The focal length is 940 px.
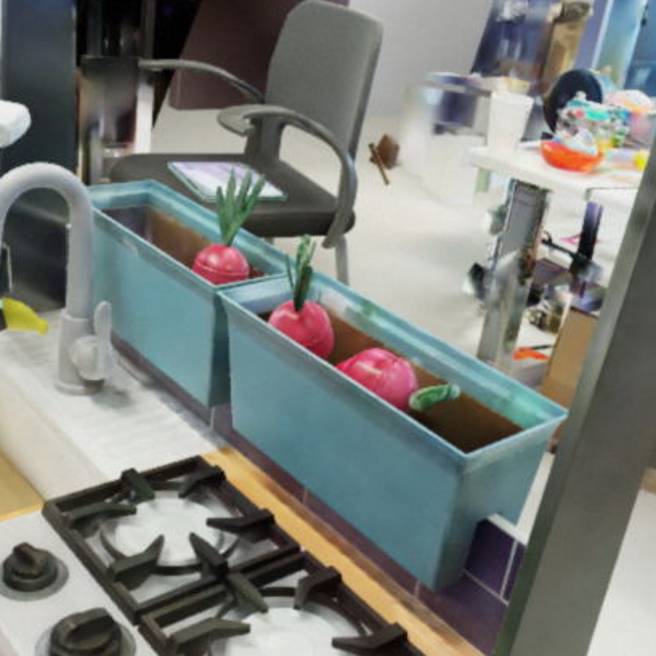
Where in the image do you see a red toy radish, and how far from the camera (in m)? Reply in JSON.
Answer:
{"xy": [311, 323], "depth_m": 0.691}

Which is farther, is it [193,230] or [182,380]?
[193,230]

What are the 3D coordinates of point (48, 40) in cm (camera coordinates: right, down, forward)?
(-27.1, -27.8, 91.1)

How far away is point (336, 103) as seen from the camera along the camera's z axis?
1.894m

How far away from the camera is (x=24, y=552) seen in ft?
1.984

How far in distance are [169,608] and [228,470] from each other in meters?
0.209

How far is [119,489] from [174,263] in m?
0.187

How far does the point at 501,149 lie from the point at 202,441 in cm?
120.1

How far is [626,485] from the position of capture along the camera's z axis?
51.5 cm

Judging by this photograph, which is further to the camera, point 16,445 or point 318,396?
point 16,445

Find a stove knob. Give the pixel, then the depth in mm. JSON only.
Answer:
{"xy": [31, 576], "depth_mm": 601}

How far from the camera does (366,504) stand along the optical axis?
639 millimetres

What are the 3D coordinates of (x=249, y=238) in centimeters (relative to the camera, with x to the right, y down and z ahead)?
(-7.0, -8.0, 83.6)

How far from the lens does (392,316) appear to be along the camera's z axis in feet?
2.329

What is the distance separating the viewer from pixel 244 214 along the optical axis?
0.785 meters

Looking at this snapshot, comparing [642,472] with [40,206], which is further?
[40,206]

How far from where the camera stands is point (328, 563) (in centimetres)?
69.4

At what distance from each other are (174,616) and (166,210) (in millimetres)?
453

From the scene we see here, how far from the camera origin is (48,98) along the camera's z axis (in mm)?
934
